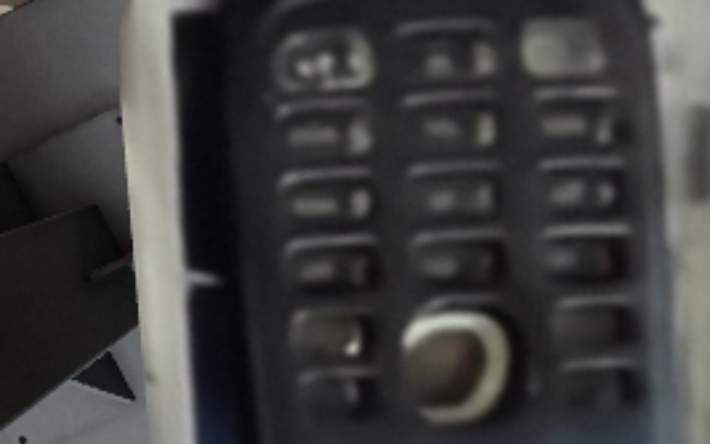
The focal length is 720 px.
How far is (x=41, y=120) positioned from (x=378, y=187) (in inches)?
27.75

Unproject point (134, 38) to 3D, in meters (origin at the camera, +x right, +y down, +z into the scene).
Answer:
(-0.022, -0.019, 0.077)

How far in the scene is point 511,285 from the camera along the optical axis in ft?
0.248

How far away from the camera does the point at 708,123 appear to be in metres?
0.069

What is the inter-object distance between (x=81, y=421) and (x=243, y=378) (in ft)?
2.424

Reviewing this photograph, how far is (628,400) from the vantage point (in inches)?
2.99

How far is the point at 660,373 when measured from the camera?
7.5cm

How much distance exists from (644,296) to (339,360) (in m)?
0.034

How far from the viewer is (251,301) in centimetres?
8.1

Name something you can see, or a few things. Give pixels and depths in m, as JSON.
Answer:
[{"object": "keypad phone", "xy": [448, 155], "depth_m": 0.074}]

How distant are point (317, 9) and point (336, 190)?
0.019 meters

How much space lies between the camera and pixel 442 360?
7.8 cm

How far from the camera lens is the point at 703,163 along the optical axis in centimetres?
7.0

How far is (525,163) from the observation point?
0.238ft

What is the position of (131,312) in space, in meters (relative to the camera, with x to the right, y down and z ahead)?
(-0.194, 0.079, 0.688)
